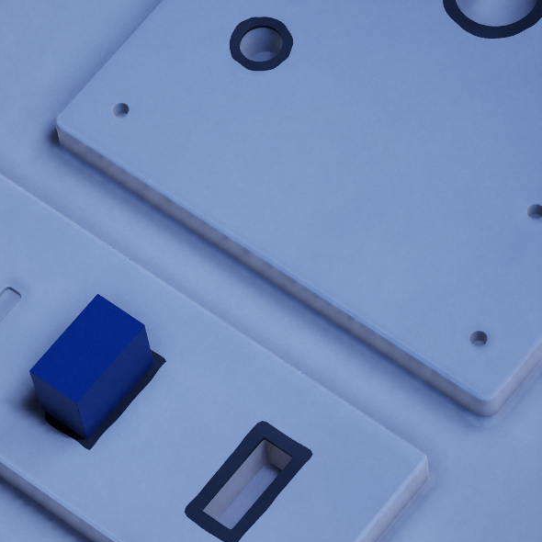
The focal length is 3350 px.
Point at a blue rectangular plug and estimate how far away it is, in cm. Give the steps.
Location: (86, 391)
Edge pixels: (50, 414), (134, 318)
Apparent span = √((134 - 50)² + (414 - 318)²) = 128 px
Actual span ≈ 2.6 cm
Distance = focal length · actual span / apparent span = 3350 · 2.6 / 128 = 68.0 cm
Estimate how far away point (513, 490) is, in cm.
64.3
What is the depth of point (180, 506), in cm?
64.2
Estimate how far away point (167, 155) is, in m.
0.676
